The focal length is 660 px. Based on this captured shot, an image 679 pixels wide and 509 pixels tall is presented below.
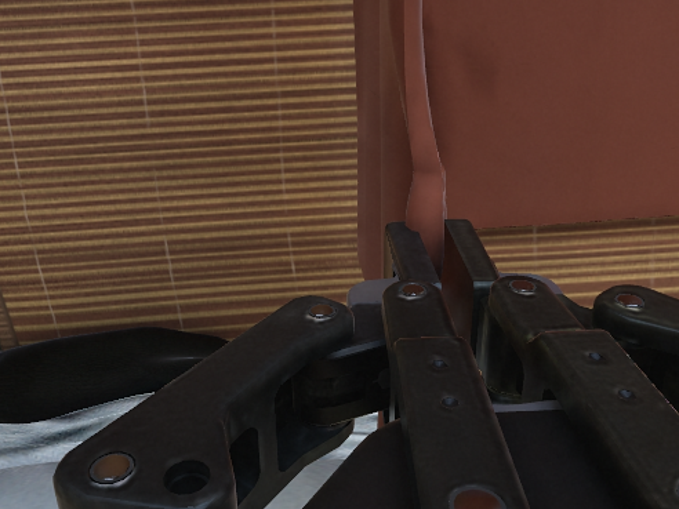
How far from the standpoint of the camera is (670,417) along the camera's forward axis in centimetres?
8.6

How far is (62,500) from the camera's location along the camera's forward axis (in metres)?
0.082

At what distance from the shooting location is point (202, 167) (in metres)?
0.426

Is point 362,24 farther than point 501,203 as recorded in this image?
No

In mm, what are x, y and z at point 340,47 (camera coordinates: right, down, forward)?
(0, -129, 407)

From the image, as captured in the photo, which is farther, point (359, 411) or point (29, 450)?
point (29, 450)

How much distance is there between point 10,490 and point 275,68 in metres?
0.273

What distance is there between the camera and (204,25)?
397 millimetres

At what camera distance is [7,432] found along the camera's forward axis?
1.204 ft

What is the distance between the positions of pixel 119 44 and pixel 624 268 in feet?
1.202

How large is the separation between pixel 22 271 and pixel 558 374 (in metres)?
0.418

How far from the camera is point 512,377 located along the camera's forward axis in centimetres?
13.0

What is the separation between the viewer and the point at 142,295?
452 mm

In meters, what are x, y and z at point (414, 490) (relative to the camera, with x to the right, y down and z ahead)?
(0.009, 0.028, 0.079)

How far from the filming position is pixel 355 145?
42.9 cm

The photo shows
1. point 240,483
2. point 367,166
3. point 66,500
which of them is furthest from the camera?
point 367,166

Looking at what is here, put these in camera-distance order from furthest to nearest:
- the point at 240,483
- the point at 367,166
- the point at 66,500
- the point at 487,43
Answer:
the point at 487,43, the point at 367,166, the point at 240,483, the point at 66,500

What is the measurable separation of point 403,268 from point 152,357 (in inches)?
12.52

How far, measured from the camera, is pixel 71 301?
1.467ft

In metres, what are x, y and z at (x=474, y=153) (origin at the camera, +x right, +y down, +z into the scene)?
(0.085, -0.064, 0.420)

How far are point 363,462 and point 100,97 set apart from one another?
37.2 cm

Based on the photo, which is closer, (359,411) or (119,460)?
(119,460)
